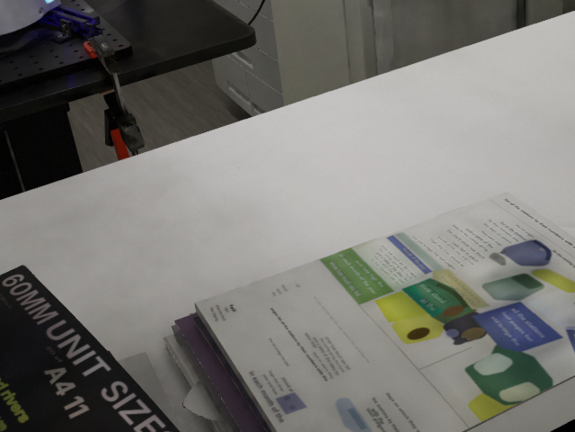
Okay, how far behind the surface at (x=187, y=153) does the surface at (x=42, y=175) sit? 26.4 cm
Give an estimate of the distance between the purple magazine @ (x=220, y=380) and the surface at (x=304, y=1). 164.2 cm
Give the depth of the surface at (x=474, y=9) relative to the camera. 211.7 cm
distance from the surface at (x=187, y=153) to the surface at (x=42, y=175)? 34.1 cm
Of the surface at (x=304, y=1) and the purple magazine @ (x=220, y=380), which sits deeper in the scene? the surface at (x=304, y=1)
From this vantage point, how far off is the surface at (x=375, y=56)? 200.5 cm
